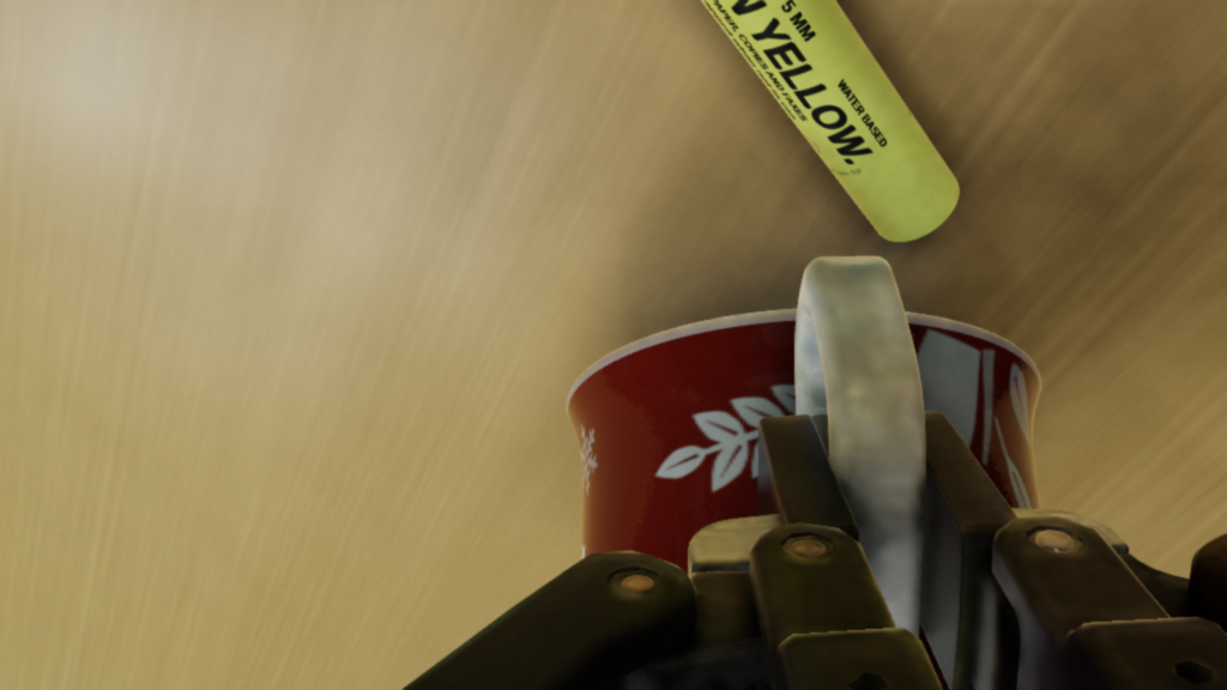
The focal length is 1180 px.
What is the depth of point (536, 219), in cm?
23.6
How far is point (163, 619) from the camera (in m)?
0.330
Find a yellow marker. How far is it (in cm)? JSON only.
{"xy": [818, 46], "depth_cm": 19.2}
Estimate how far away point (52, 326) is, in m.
0.253
